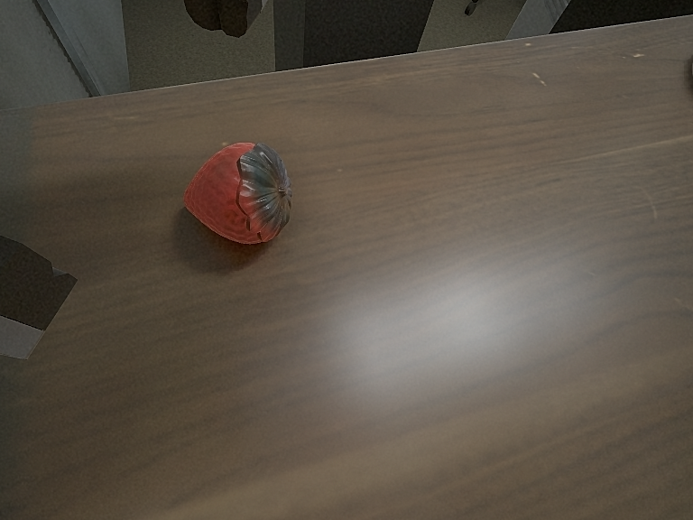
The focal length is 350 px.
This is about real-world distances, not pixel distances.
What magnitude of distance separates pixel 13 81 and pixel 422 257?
0.805m

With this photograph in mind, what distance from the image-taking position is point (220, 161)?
0.131 metres

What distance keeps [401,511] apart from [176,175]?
0.177 m

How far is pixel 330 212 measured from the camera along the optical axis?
17.7cm

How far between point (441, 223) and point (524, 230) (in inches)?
1.66

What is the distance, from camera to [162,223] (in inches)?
6.28

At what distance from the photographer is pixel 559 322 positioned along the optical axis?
169 mm

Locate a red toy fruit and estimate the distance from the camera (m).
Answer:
(248, 210), 0.130 m

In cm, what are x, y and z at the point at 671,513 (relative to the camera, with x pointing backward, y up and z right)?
(-14.2, -9.1, 11.6)

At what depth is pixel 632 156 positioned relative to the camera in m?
0.225

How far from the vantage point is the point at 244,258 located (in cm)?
15.8

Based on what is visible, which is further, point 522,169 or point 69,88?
point 69,88

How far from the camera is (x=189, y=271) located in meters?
0.151

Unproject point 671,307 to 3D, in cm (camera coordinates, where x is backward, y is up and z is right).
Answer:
(-18.2, -2.2, 14.8)

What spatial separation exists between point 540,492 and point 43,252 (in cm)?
22.6

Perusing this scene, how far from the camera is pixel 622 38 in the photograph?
0.921 ft

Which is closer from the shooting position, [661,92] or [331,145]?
[331,145]

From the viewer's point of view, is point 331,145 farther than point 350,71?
No
